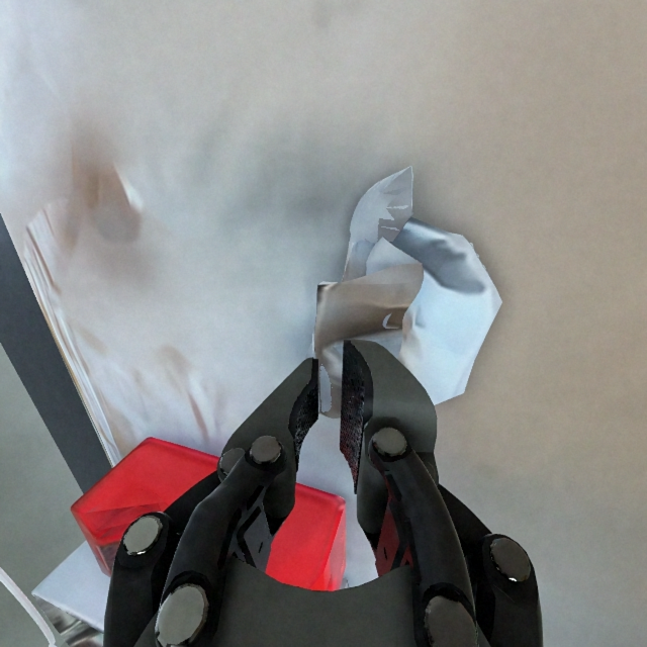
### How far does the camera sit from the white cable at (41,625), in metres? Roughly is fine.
0.20 metres

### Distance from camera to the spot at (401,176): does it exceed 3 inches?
yes

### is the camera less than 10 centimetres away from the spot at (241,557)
yes

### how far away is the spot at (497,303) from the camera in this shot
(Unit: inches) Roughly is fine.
5 inches

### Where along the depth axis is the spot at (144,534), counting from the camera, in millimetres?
70 millimetres

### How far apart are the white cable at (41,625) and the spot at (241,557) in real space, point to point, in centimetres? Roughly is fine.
26 centimetres

